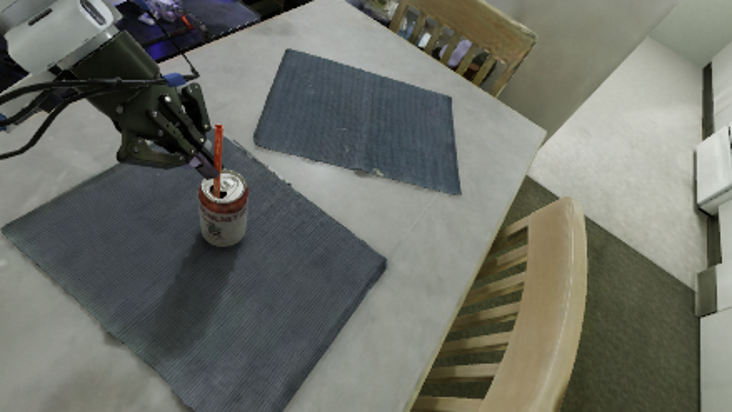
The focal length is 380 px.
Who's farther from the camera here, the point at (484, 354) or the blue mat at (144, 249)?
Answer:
the point at (484, 354)
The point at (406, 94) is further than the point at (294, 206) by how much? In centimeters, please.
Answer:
26.7 centimetres
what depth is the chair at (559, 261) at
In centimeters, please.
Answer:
62.7 centimetres
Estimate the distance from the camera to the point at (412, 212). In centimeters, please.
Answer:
72.7 centimetres
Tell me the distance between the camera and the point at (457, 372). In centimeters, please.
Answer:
65.3 centimetres
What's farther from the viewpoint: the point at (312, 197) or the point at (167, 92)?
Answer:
the point at (312, 197)
